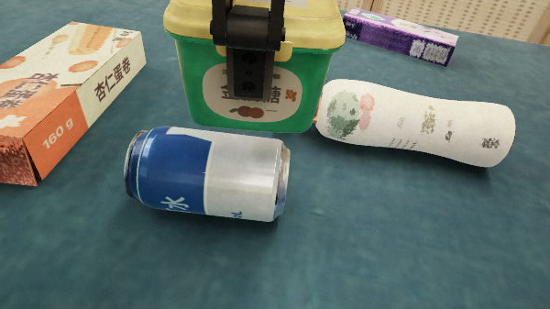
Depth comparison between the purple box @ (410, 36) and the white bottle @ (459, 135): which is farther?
The purple box is further.
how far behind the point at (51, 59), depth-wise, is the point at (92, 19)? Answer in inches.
Around 7.5 inches deeper.
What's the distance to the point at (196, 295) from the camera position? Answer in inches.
Estimated at 8.8 inches.
